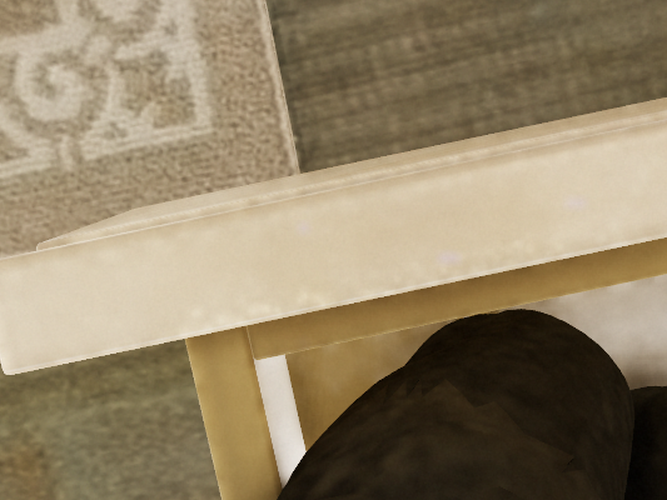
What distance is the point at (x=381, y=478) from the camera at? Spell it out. One hundred sixty-eight millimetres
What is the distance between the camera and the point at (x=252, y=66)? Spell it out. Seven hundred ninety-five millimetres
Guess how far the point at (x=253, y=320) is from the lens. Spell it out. One hundred fifty-seven millimetres
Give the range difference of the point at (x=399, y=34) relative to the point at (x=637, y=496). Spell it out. Five hundred seventy-one millimetres
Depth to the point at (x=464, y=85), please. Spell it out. Eight hundred eight millimetres
